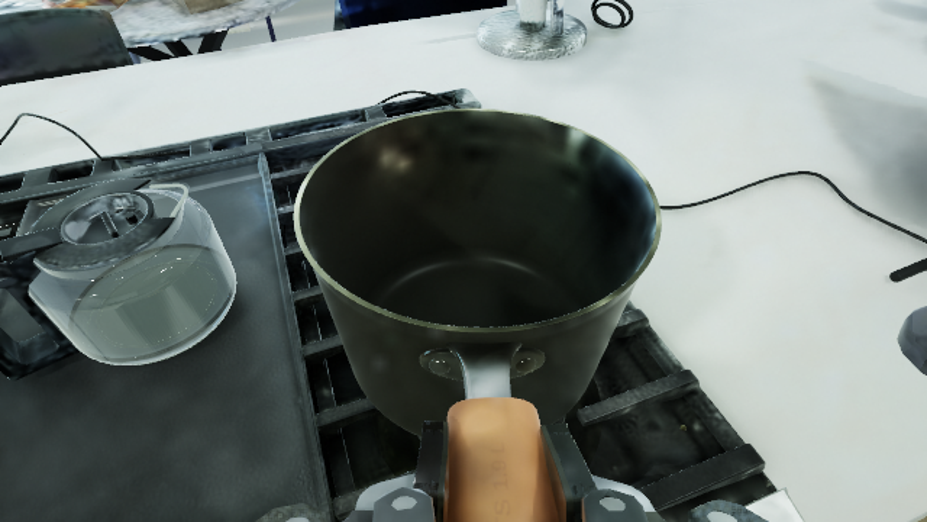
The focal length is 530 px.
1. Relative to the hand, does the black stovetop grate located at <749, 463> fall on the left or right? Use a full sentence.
Aligning the TCP with the black stovetop grate located at <749, 463> requires a shift to the right.
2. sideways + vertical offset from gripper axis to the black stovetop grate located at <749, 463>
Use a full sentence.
The alignment correction needed for the black stovetop grate located at <749, 463> in the gripper's frame is 165 millimeters right and 90 millimeters down.
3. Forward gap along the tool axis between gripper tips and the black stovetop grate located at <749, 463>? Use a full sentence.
The forward distance from the fingertips along the gripper's axis to the black stovetop grate located at <749, 463> is 162 millimeters.
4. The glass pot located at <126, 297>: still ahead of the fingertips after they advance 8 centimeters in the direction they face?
Yes
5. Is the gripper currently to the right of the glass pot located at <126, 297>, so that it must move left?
Yes
